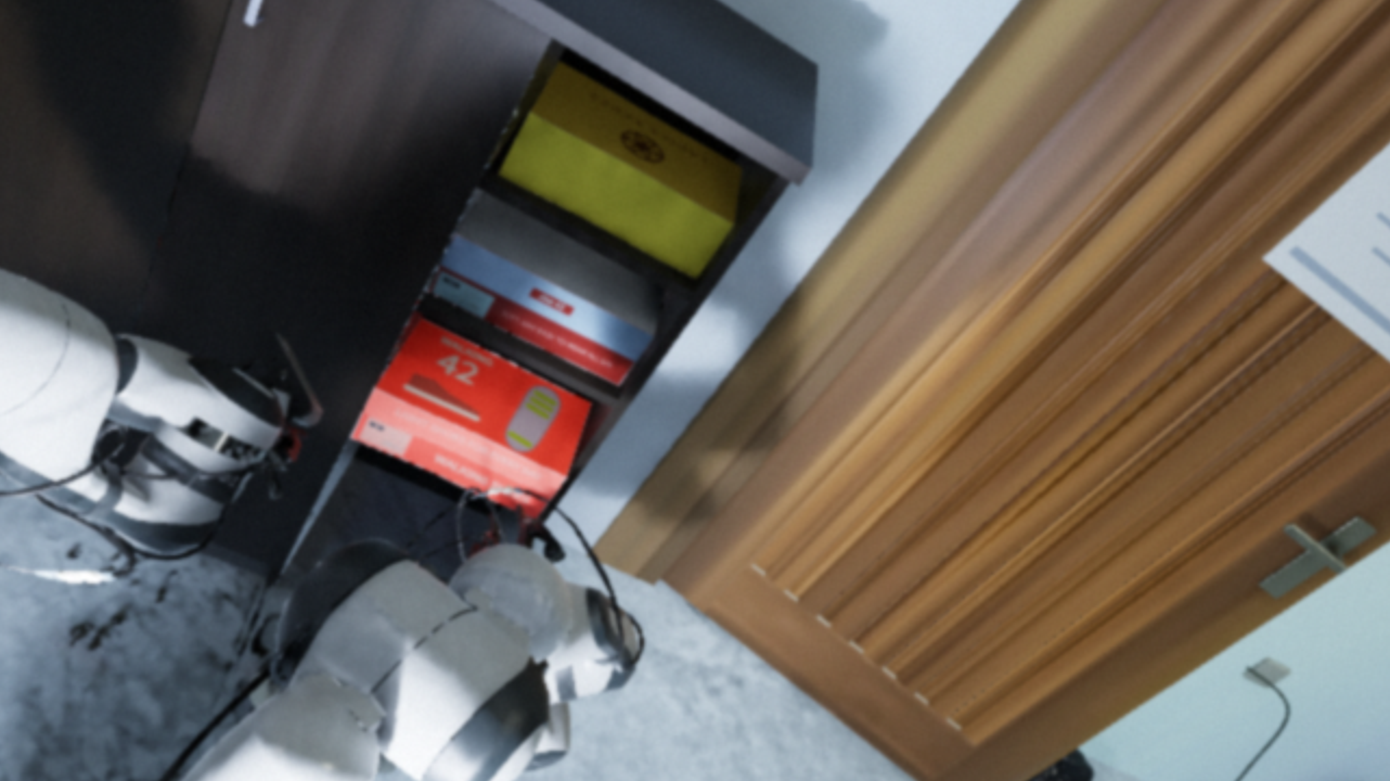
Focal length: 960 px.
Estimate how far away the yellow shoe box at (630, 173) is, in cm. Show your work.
Physical span ≈ 28.5 cm
Edges: (527, 116), (730, 229)
Apparent span = √((730 − 527)² + (229 − 116)²) = 232 px
Distance = focal length × physical span / apparent span = 960 × 28.5 / 232 = 117.9 cm
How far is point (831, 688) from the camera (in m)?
2.091
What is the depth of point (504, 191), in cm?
119.2
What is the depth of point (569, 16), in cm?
104.7
